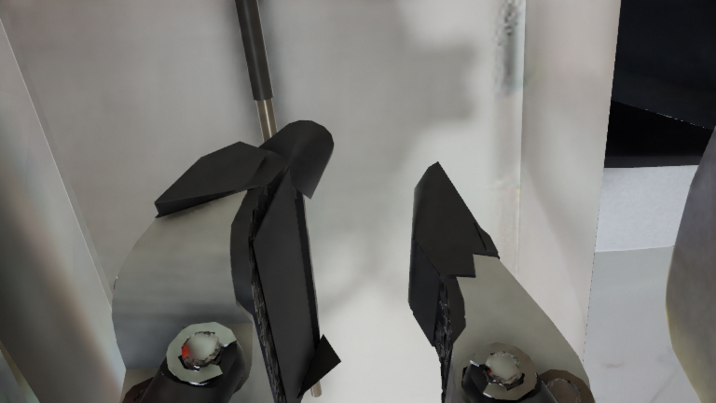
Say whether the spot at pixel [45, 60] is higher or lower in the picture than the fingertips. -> Higher.
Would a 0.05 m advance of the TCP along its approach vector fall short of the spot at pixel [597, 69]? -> No.
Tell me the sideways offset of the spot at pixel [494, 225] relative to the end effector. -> 0.042 m right.
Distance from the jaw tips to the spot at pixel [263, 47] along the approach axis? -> 0.040 m.
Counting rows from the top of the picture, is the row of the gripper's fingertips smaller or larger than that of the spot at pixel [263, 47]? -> Larger.
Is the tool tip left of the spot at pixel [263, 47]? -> No.
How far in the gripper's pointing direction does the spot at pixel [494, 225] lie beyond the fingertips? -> 0.038 m.
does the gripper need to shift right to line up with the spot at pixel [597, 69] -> Yes.
